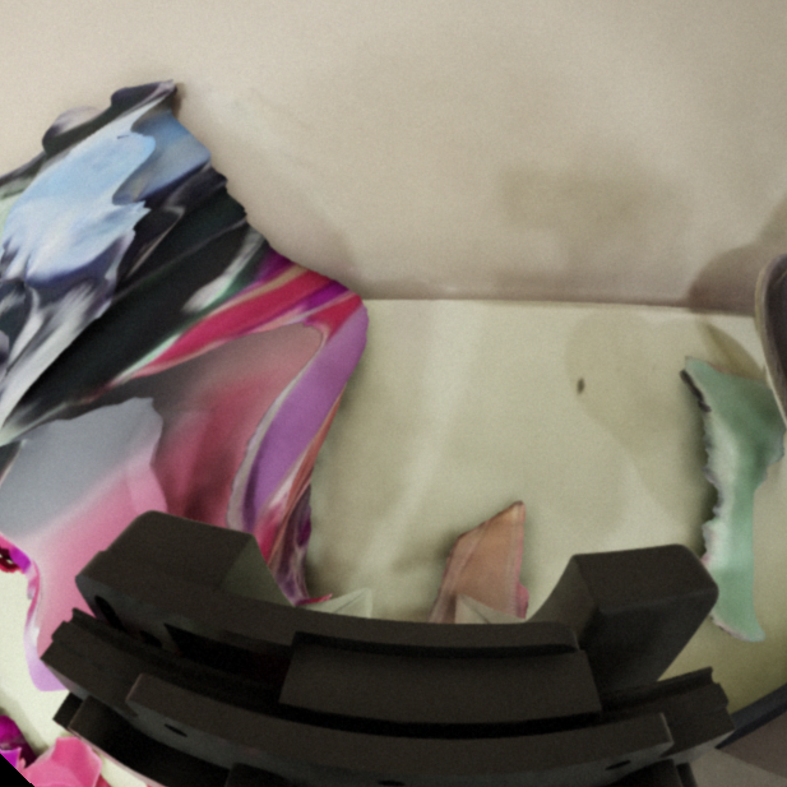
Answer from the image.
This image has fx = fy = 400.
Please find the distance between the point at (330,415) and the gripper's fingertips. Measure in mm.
approx. 91 millimeters

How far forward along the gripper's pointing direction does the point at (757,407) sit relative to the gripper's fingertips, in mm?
approx. 52 millimeters

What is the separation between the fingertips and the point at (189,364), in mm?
approx. 122 millimeters

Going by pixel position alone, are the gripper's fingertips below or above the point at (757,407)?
below

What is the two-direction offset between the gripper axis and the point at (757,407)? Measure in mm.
right 185 millimeters; up 57 millimeters

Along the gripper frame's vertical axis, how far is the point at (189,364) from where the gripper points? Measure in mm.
up 93 millimeters

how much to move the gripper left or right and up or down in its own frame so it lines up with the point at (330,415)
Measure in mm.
left 42 millimeters; up 52 millimeters

